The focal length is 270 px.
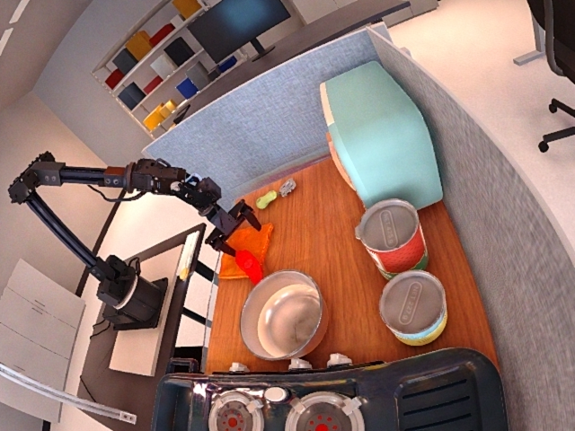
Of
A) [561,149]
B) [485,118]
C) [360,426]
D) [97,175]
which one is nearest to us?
[360,426]

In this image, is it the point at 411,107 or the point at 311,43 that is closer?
the point at 411,107

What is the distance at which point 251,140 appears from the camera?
605 mm

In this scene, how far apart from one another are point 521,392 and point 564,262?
0.16 m

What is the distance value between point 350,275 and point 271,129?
1.183 ft

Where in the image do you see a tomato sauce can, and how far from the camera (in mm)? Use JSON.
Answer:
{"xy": [393, 267], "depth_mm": 274}

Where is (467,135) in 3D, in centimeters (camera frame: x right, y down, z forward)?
(12.5, -5.6, 15.6)

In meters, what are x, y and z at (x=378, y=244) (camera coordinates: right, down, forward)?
(0.093, 0.030, 0.269)

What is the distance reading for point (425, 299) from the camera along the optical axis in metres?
0.23

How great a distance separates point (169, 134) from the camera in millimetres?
636

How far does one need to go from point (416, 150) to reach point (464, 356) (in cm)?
20.6

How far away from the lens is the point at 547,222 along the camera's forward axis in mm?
81

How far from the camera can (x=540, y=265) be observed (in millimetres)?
95

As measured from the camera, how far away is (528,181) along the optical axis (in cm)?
9.4

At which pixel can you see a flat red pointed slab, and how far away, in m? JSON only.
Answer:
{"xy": [248, 260], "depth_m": 0.438}

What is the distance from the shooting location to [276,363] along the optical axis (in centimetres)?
32.4

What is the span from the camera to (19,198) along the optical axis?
26.9 centimetres

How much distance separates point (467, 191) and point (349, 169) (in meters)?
0.12

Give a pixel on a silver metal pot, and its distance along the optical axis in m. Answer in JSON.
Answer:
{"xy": [273, 331], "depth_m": 0.357}

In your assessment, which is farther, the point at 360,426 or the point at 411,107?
the point at 411,107
